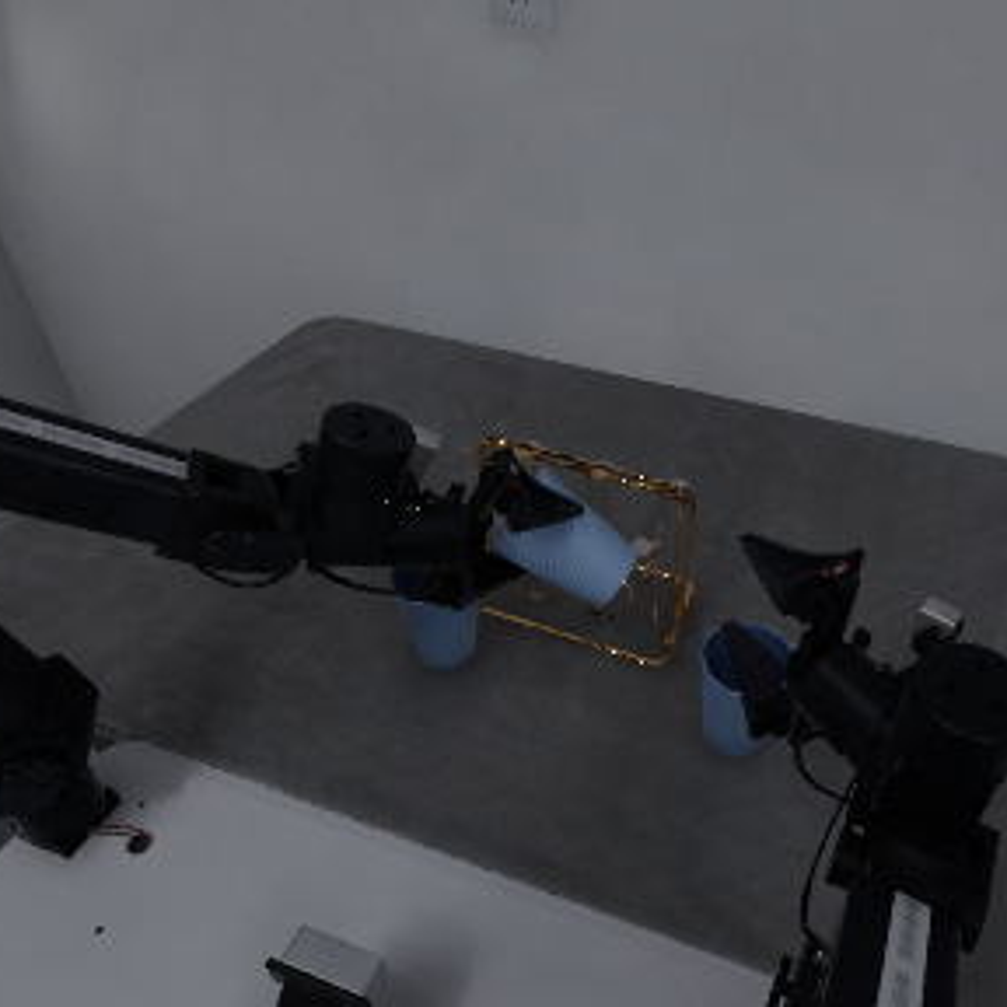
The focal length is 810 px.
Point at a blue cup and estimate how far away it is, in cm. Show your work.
Pixel: (589, 575)
Edges: (545, 579), (591, 510)
Size in the image = √((591 − 545)² + (579 − 510)²) = 83 px
True size ≈ 6.8 cm
Depth = focal length × true size / size in the image = 810 × 6.8 / 83 = 66.4 cm
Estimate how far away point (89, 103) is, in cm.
127.9
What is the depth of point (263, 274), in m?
1.377
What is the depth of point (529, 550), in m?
0.648
